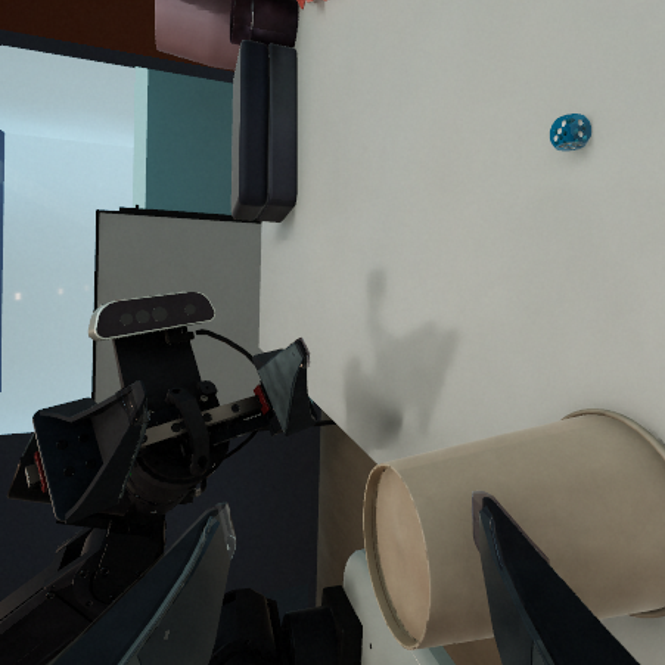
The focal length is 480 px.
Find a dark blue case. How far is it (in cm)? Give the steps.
Position in the image: (255, 123)
Endpoints: (249, 221), (251, 41)
Span in the image = sqrt((251 - 249)^2 + (221 - 41)^2) = 180 px
Real span ≈ 27.7 cm
Distance from the camera = focal length * real span / span in the image = 480 * 27.7 / 180 = 73.9 cm
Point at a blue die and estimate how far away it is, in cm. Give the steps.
Position in the image: (577, 126)
Endpoints: (570, 113), (570, 150)
Span in the image = 150 - 113 = 37 px
Real span ≈ 1.5 cm
Distance from the camera = focal length * real span / span in the image = 480 * 1.5 / 37 = 19.5 cm
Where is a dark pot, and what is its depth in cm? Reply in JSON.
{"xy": [252, 15], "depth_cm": 72.3}
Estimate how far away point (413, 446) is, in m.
0.35
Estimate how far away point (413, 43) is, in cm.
36.4
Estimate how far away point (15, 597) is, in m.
0.36
